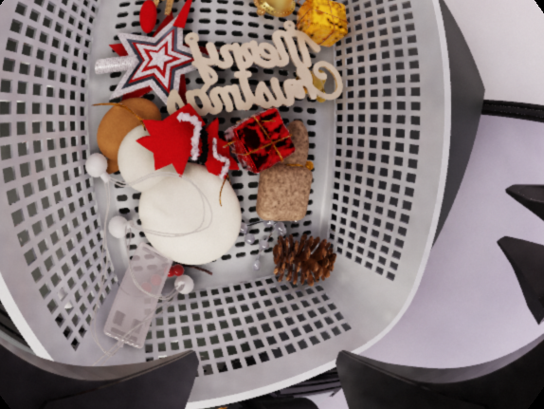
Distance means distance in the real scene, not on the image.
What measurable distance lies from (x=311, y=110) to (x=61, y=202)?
204 millimetres

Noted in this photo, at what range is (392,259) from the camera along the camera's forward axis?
0.16 m

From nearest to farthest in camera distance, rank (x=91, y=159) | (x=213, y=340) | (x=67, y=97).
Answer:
(x=67, y=97) → (x=91, y=159) → (x=213, y=340)

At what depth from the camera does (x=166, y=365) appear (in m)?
0.06

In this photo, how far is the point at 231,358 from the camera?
0.444ft

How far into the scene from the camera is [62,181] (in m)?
0.10

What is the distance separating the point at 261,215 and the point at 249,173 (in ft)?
0.12

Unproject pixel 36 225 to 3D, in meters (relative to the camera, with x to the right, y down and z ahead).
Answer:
(-0.204, 0.020, 0.122)

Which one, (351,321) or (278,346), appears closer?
(278,346)

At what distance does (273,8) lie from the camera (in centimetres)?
14.2

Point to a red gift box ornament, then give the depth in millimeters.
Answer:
[253,139], 139 millimeters

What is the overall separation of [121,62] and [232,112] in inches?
3.67

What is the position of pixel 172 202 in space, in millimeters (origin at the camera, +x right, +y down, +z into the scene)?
(-68, -1, 146)

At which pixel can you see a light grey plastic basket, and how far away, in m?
[368,320], 0.167 m

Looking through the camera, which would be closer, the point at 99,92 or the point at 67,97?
the point at 67,97

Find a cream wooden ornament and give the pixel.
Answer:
[302, 72]

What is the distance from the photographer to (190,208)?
0.15 m

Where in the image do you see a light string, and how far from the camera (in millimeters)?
[117,229], 139 millimeters

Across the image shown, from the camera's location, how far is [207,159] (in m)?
0.15

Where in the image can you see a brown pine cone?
(326, 261)

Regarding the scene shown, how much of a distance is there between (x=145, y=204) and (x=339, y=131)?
18.1 cm

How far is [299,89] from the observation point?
0.16 metres
